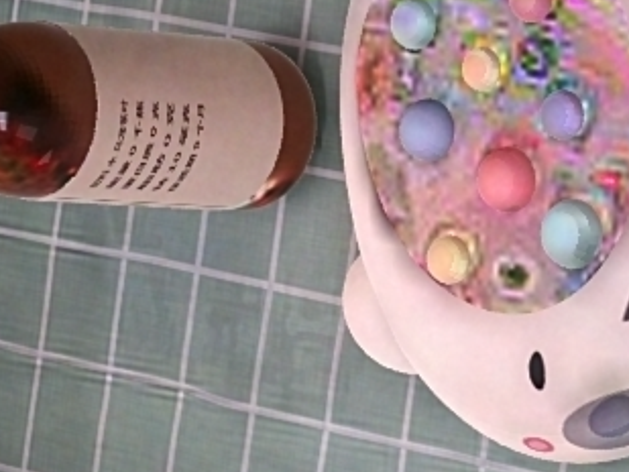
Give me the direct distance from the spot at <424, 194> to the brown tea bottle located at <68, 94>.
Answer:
0.4 ft
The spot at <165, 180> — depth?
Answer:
6.4 ft
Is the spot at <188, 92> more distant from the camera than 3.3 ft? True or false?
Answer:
true
